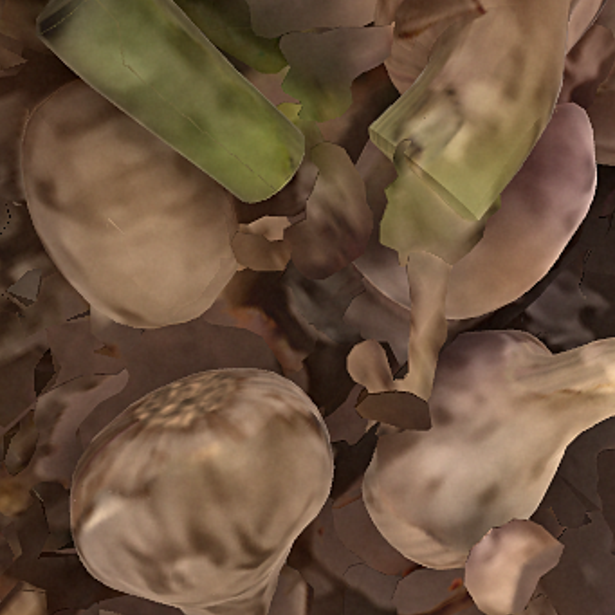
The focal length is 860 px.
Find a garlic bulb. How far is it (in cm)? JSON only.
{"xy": [152, 478], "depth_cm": 14.8}
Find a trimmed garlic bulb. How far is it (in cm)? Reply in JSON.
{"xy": [507, 415], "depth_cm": 16.9}
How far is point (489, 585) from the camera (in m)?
0.155
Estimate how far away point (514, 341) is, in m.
0.177
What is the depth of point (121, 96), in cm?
13.3
